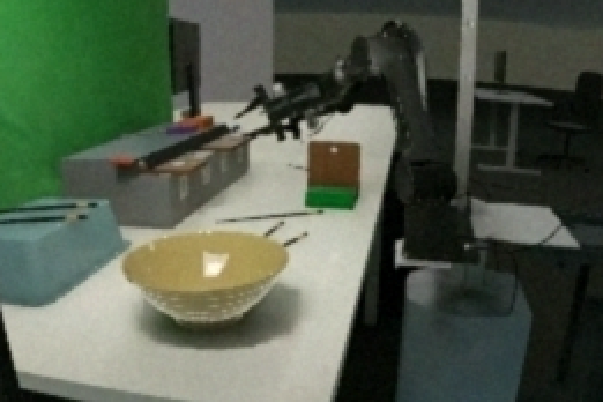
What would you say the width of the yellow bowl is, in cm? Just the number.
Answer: 17.8
